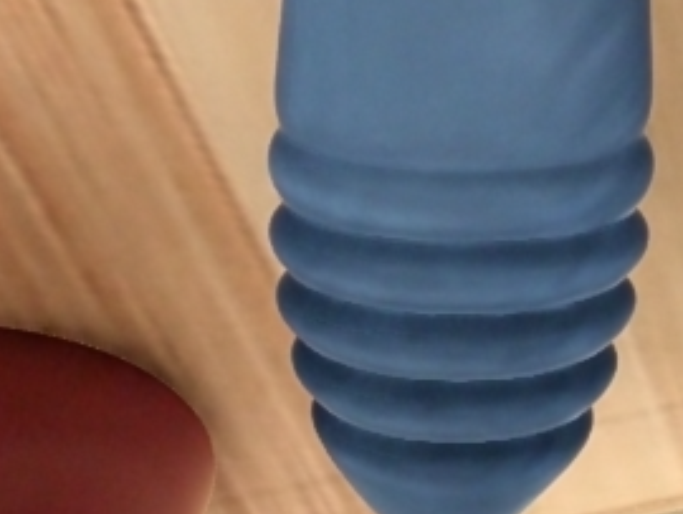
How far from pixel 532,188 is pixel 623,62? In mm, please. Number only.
9

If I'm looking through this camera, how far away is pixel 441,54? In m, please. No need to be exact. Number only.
0.10

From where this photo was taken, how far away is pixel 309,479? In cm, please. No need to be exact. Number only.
20

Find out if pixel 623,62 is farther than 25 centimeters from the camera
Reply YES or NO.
NO.

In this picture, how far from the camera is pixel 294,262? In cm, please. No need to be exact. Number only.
11

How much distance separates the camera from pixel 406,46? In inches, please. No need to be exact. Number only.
4

